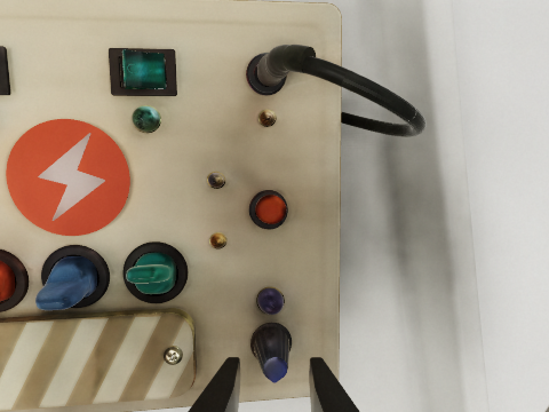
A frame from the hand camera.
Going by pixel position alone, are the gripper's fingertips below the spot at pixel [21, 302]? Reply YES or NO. YES.
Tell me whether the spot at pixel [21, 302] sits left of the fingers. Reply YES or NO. YES.
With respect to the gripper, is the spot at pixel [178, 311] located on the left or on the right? Left.
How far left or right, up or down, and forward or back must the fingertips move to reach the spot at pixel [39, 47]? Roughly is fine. Left by 8cm / up by 10cm / forward by 3cm.
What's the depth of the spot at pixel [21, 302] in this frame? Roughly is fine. 12cm.
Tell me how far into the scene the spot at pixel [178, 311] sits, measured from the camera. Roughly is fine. 13cm.
